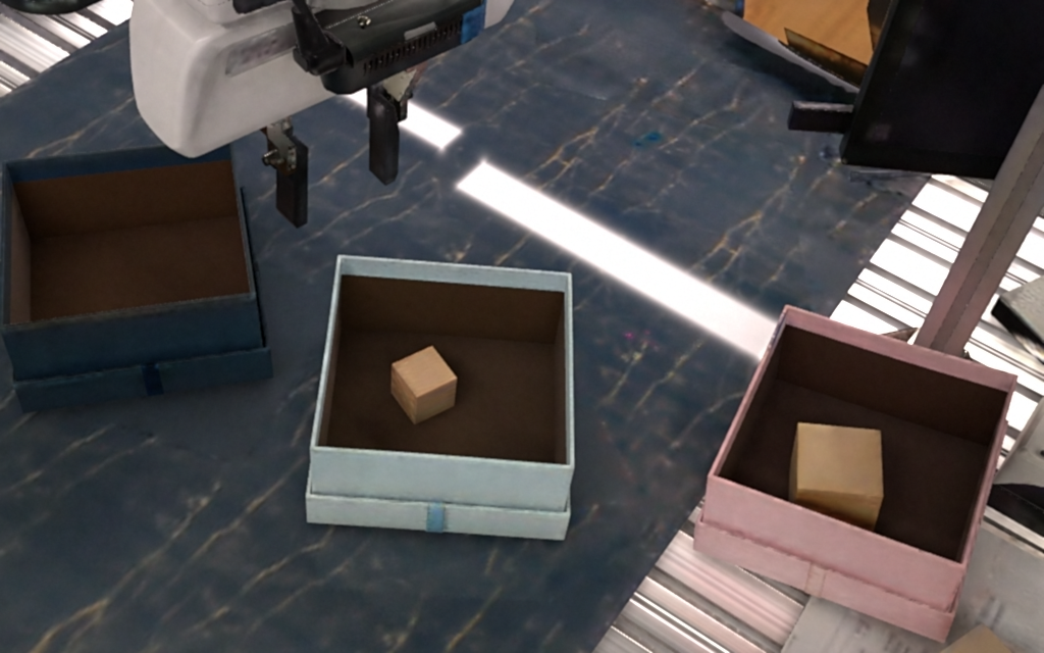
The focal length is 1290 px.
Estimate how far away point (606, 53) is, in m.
1.080
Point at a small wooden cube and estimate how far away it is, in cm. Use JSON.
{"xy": [429, 393], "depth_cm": 78.7}
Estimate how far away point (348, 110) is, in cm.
100.2
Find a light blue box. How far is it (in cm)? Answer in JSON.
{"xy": [471, 307], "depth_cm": 82.9}
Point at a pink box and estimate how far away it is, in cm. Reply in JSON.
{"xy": [818, 584], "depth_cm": 73.9}
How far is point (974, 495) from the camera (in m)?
0.786
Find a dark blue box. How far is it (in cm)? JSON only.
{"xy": [168, 238], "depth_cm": 88.1}
